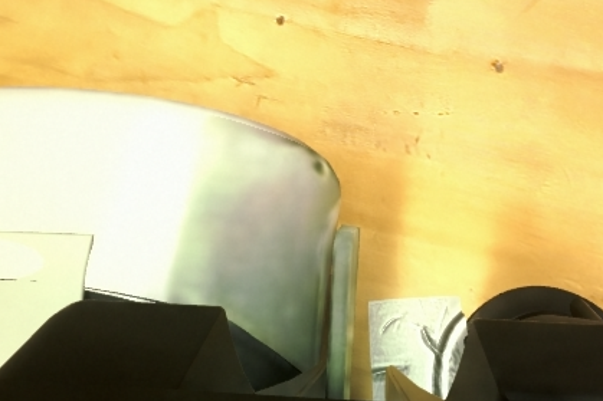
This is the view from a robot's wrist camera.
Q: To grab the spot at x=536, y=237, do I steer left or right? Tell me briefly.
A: Pretty sure it's right.
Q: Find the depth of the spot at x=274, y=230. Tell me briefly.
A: That's 13.3 cm.
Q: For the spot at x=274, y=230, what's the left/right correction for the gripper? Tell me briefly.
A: 2.8 cm left, approximately.
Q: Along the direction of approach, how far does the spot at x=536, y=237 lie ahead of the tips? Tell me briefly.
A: Approximately 8.7 cm.
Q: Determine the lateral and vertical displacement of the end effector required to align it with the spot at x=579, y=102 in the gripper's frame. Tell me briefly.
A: Move the gripper 13.0 cm right and 6.3 cm up.
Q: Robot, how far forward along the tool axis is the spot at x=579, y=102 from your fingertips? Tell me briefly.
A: That'd be 14.3 cm.
